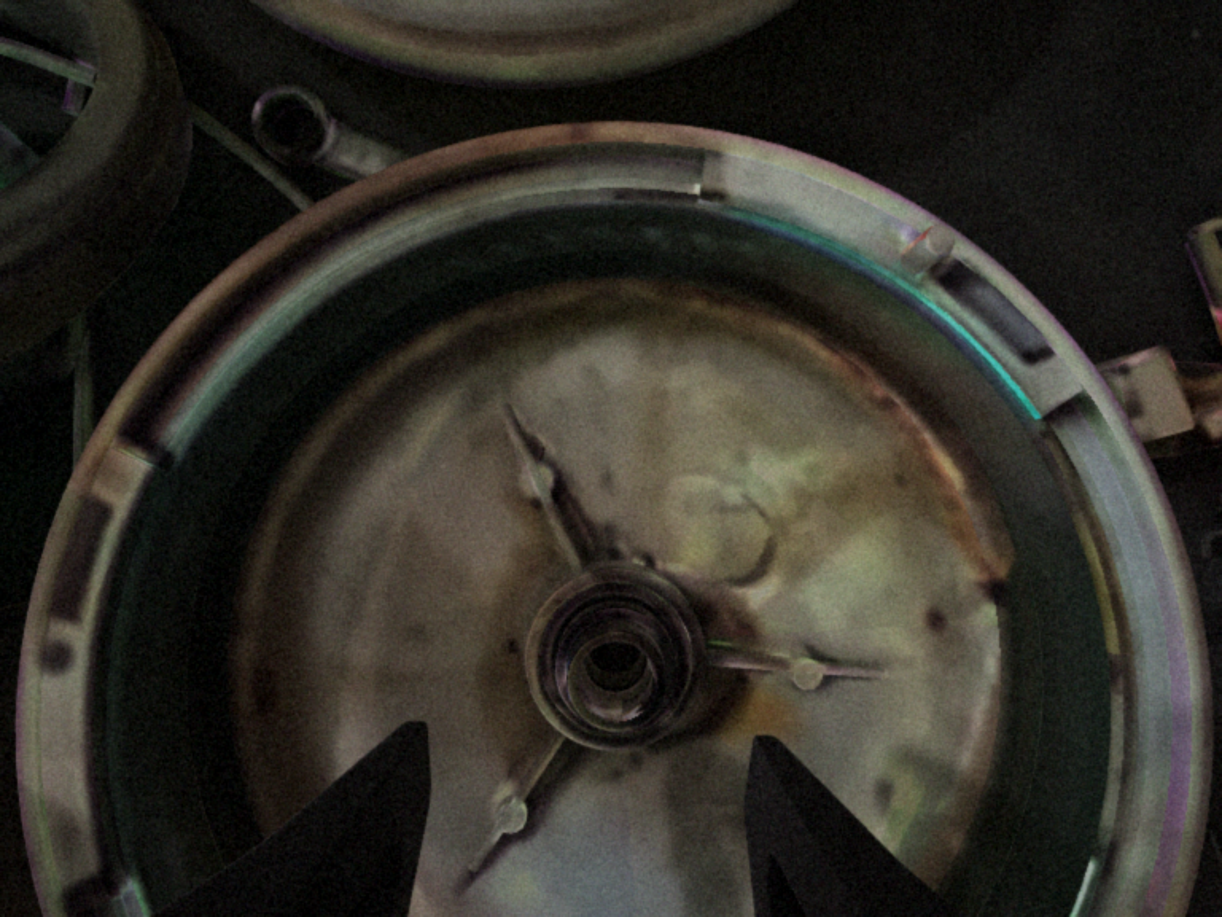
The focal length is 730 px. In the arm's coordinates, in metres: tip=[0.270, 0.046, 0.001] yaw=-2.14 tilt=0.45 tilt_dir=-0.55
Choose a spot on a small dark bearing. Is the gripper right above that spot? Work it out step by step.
Small dark bearing: pixel (630, 714)
Going straight down, the gripper lands at: (595, 664)
Error right in the image ≈ 0.007 m
Error up in the image ≈ -0.002 m
Image right, in the arm's axes = (cos(yaw), sin(yaw)) = (cos(-2.14), sin(-2.14)) = (-0.539, -0.842)
Image up, in the arm's axes = (-sin(yaw), cos(yaw)) = (0.842, -0.539)
Move = error right × image right + error up × image up = 0.007 × (-0.539, -0.842) + (-0.002) × (0.842, -0.539) = (-0.005, -0.005) m
New position = tip + move = (0.270, 0.046) + (-0.005, -0.005) = (0.265, 0.041) m
Length of the move = √((-0.005)² + (-0.005)²) = 0.007 m
Lined up (within 0.02 m)? 0.007 < 0.02, so yes
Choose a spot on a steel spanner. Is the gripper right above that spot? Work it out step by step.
Steel spanner: pixel (342, 159)
Going straight down, the gripper lands at: (595, 664)
Error right in the image ≈ -0.066 m
Error up in the image ≈ 0.117 m
Image right, in the arm's axes = (cos(yaw), sin(yaw)) = (cos(-2.14), sin(-2.14)) = (-0.539, -0.842)
Image up, in the arm's axes = (-sin(yaw), cos(yaw)) = (0.842, -0.539)
Move = error right × image right + error up × image up = -0.066 × (-0.539, -0.842) + 0.117 × (0.842, -0.539) = (0.134, -0.007) m
New position = tip + move = (0.270, 0.046) + (0.134, -0.007) = (0.404, 0.039) m
Length of the move = √(0.134² + (-0.007)²) = 0.134 m
Lined up (within 0.02 m)? 0.134 ≥ 0.02, so no
